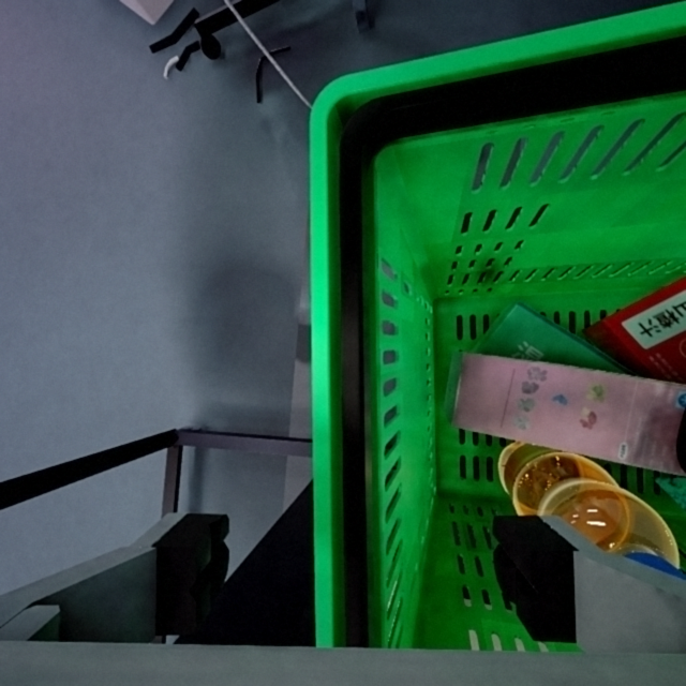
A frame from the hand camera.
[request] Quick one: the long pink box seen at [612, 413] or the surface at [110, 535], which is farther out from the camera?
[reply] the surface at [110, 535]
[request] Tell me how far into the scene the green basket seen at [378, 164] sits, measured from the camera.
[reply] about 12.3 cm
[request] Checking: how far is the long pink box seen at [612, 413] from the green basket seen at [378, 164]?
[reply] about 19.1 cm
[request] From where this photo was taken, how far away is the surface at [98, 227]?
[reply] about 129.4 cm
[request] Distance of the surface at [271, 131] from the lens?
[reply] about 112.4 cm
